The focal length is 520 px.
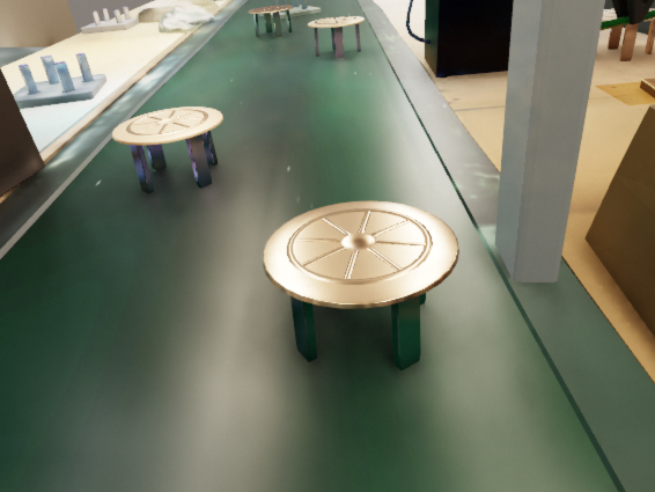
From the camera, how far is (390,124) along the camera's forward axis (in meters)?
0.636

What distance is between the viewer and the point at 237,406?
0.900ft

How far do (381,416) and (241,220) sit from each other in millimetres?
244

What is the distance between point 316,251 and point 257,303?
3.35 inches

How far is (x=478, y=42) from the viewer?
2.471 feet

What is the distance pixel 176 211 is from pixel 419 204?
221 mm

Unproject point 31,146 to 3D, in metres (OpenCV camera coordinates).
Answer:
(-0.319, -0.107, 0.561)

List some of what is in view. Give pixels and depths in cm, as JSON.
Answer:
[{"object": "blue-grey jig", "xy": [30, 97], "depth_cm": 82.7}]

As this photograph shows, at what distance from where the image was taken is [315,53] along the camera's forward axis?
40.84 inches

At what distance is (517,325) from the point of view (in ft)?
1.014

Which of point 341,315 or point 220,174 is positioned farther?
point 220,174

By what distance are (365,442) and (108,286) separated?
0.234m

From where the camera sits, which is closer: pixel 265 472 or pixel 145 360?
pixel 265 472

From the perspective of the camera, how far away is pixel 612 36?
2.734 ft

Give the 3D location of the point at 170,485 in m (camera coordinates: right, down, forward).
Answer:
(-0.072, 0.109, 0.238)

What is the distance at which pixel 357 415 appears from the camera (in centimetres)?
26.3

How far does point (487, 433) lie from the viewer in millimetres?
247

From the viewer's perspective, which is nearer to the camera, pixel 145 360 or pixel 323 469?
pixel 323 469
